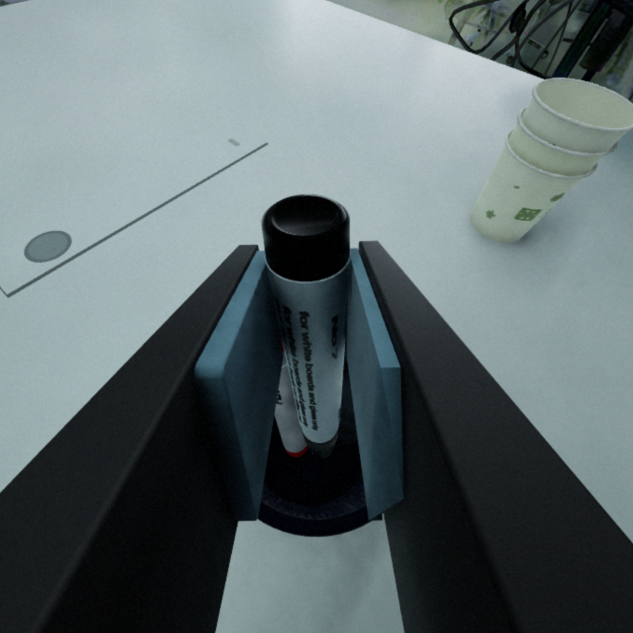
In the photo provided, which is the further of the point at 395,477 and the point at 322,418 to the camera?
the point at 322,418

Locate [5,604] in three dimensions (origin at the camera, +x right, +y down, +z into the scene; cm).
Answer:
(-1.5, 1.4, 1.6)

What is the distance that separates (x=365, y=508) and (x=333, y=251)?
0.103m

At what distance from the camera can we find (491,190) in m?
0.283

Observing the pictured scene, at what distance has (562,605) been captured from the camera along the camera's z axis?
15 mm

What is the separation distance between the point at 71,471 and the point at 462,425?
0.091ft

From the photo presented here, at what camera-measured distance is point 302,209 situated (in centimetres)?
5.4

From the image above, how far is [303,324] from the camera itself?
63 millimetres

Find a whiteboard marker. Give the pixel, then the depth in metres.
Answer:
(314, 354), 0.072 metres

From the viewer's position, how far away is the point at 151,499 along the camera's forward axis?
0.079 feet

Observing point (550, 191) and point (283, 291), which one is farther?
point (550, 191)

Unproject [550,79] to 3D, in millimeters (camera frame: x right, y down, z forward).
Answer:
(188, -192, 233)

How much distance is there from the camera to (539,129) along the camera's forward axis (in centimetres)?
22.4

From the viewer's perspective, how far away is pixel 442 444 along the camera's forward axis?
2.2 centimetres

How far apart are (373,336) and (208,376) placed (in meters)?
0.019

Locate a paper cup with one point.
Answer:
[561, 160]

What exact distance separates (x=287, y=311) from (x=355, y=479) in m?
0.181

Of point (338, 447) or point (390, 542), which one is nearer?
point (390, 542)

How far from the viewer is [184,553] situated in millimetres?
30
